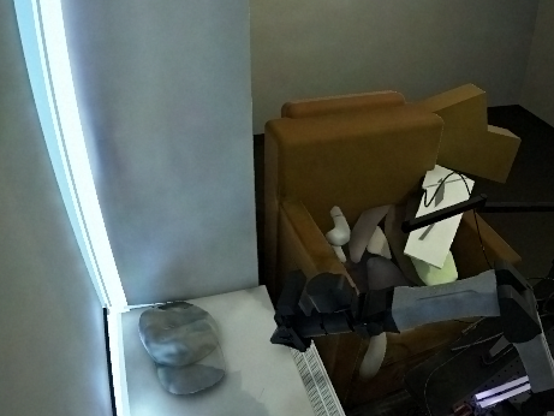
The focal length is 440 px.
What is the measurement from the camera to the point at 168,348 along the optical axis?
93.3 centimetres

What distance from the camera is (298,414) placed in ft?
2.857

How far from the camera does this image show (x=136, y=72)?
0.751 metres

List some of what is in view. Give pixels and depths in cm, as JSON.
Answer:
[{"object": "light grey cap", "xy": [185, 355], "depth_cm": 94.8}]

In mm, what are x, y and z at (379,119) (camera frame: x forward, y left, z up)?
(1637, -396, 340)

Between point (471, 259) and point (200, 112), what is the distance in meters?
1.203

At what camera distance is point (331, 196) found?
1.698 m

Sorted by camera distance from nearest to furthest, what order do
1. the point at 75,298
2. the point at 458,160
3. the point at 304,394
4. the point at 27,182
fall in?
the point at 27,182 < the point at 75,298 < the point at 304,394 < the point at 458,160

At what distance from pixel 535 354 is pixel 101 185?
0.917 m

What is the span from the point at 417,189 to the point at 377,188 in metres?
0.214

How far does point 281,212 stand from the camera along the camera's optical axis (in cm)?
164.1

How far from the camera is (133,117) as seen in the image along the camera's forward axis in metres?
0.801

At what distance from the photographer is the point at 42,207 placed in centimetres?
66.6

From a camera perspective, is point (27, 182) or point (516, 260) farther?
point (516, 260)

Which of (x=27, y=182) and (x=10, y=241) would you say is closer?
(x=10, y=241)

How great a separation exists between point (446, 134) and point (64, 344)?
1.680m

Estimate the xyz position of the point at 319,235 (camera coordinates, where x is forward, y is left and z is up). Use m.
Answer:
(1.495, -0.144, -0.093)

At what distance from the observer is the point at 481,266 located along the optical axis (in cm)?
149.5
